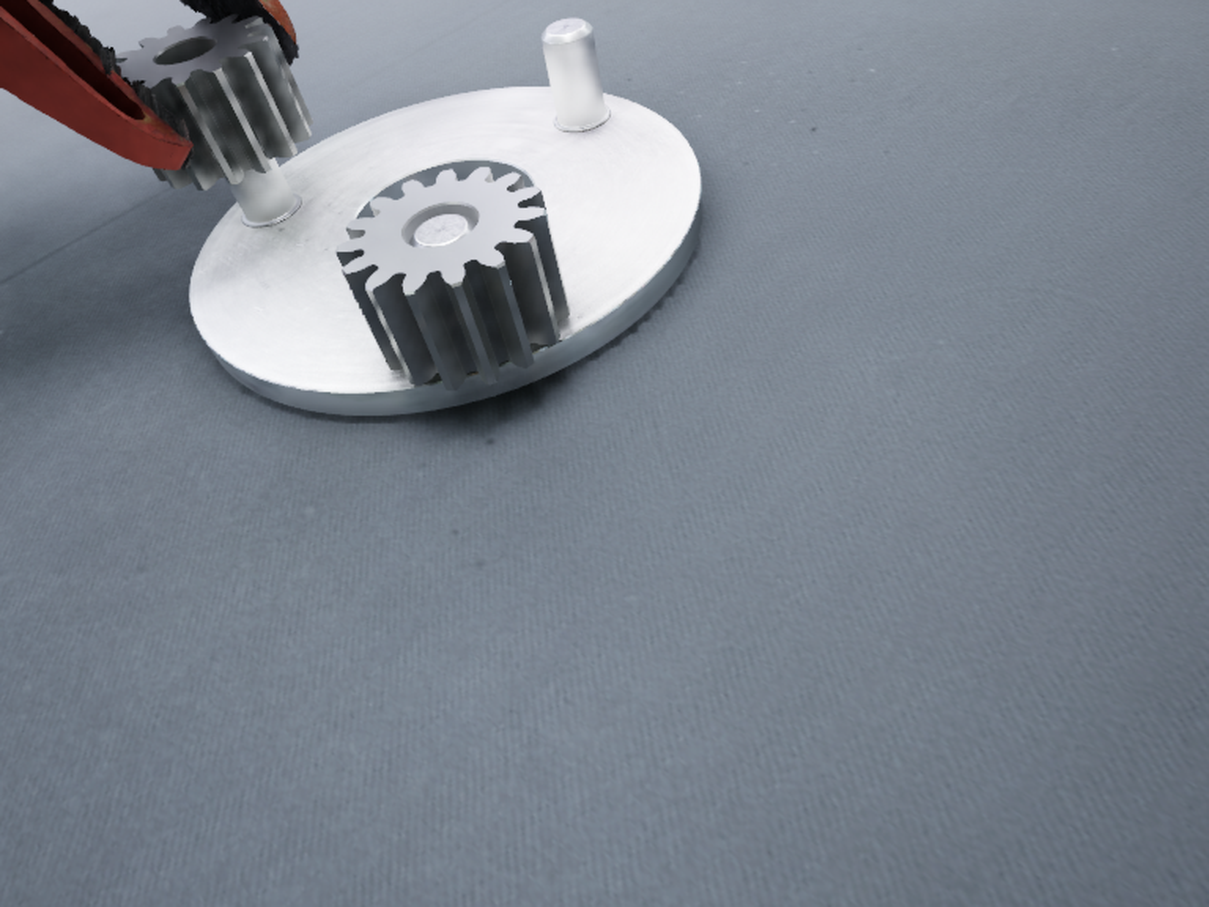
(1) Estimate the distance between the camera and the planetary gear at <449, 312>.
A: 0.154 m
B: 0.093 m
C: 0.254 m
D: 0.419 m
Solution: A: 0.154 m
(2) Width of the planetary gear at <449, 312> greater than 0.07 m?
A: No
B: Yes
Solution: A: No
